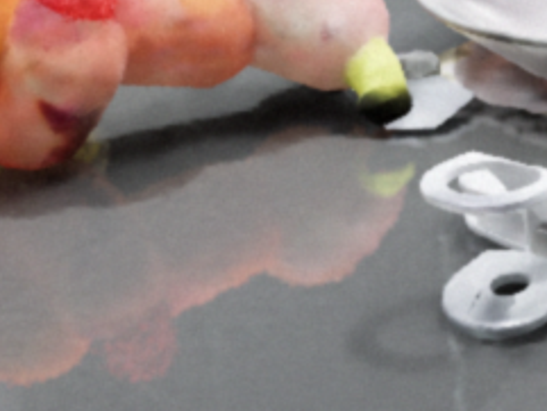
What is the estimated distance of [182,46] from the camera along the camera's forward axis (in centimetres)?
54.9

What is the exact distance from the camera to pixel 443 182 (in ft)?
1.312

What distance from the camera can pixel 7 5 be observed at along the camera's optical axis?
0.528 meters

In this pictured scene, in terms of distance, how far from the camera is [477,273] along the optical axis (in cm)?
42.2

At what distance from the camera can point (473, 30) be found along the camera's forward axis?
537 mm

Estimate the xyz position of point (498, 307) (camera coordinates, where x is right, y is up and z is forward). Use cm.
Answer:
(5.9, -2.7, 40.7)

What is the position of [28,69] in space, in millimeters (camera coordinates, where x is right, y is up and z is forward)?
(-80, 45, 523)

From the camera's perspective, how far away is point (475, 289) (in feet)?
1.366

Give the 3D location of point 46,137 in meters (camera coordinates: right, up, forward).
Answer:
(-0.077, 0.023, 0.543)

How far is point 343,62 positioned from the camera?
1.828 feet

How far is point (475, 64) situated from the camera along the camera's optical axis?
59.9 cm

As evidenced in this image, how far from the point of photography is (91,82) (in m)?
0.529
